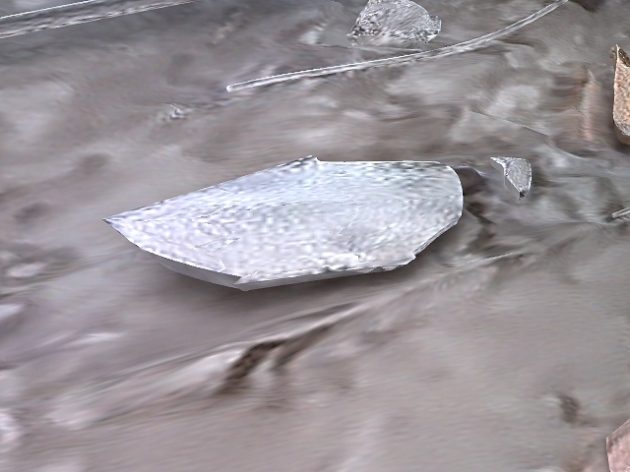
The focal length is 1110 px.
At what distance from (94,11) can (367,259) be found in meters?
0.245

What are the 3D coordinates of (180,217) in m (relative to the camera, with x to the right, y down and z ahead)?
(-0.073, -0.010, 0.606)

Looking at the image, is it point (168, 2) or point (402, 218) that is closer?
point (402, 218)

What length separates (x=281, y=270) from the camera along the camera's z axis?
0.593 m

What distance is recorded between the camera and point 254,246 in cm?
59.9

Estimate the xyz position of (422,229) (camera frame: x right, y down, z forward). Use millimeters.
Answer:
(59, -3, 604)

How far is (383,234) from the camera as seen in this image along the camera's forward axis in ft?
1.973

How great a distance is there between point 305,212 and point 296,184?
0.028 meters

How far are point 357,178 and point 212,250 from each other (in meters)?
0.092

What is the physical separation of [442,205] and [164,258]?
6.08 inches

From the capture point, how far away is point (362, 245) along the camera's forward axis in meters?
0.598

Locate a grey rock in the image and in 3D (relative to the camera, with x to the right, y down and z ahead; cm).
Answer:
(285,242), at (-1.6, 0.3, 59.8)

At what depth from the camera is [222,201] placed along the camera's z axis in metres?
0.612

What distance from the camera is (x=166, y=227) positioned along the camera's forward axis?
0.604 m

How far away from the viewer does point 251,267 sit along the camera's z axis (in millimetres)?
594

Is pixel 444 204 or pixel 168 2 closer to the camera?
pixel 444 204

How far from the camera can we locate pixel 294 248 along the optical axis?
23.54 inches
